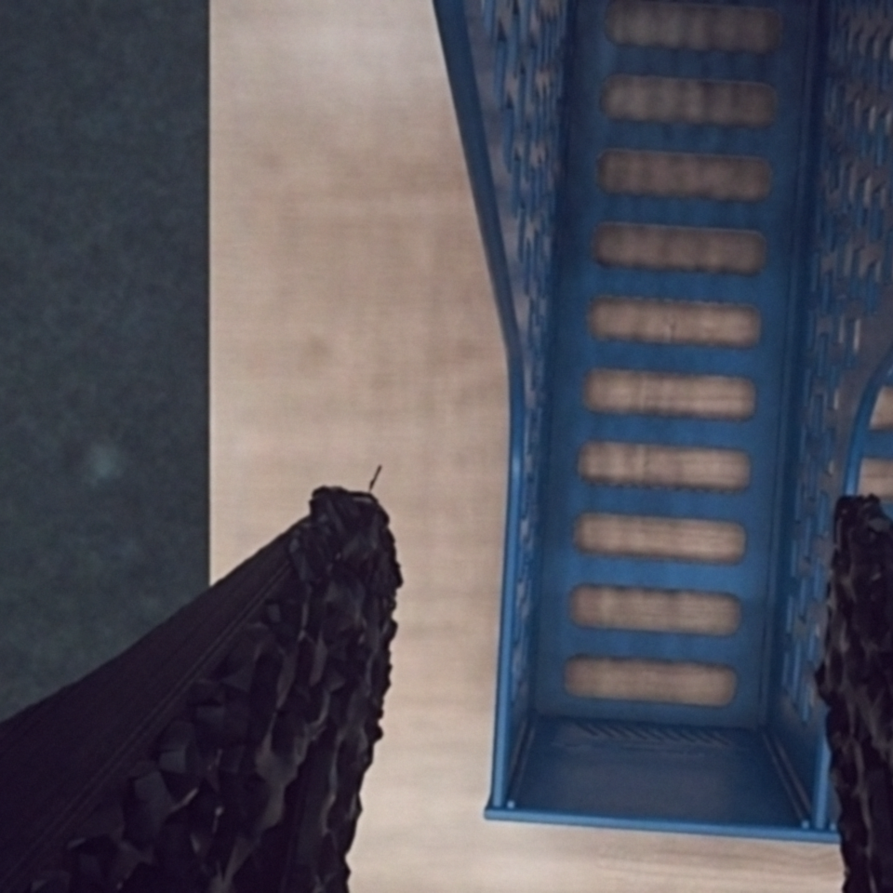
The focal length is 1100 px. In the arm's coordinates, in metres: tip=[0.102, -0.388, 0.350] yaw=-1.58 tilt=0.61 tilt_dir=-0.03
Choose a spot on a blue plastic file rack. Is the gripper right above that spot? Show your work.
Blue plastic file rack: pixel (778, 746)
Going straight down, the gripper lands at: (608, 436)
Error right in the picture ≈ 0.055 m
Error up in the picture ≈ -0.093 m
Picture right, in the arm's axes = (cos(yaw), sin(yaw)) = (cos(-1.58), sin(-1.58)) = (-0.009, -1.000)
Picture up, in the arm's axes = (-sin(yaw), cos(yaw)) = (1.000, -0.009)
Move = error right · picture right + error up · picture up = 0.055 · (-0.009, -1.000) + (-0.093) · (1.000, -0.009) = (-0.093, -0.054) m
New position = tip + move = (0.102, -0.388) + (-0.093, -0.054) = (0.009, -0.442) m
Length of the move = √((-0.093)² + (-0.054)²) = 0.108 m
Lined up (within 0.02 m)? 0.108 ≥ 0.02, so no
